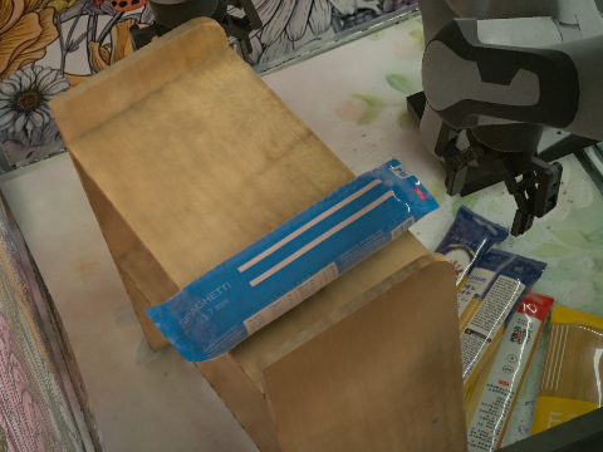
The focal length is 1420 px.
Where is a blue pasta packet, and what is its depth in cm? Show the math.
Position in the image: (256, 280)
Endpoints: (168, 341), (421, 183)
Apparent size = sqrt((421 - 168)^2 + (341 - 183)^2) = 298 px
Real size ≈ 27.8 cm
Depth = focal length * real size / apparent size = 1420 * 27.8 / 298 = 132.5 cm
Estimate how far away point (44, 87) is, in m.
2.013
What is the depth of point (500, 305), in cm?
169.0
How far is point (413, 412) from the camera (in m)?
1.402
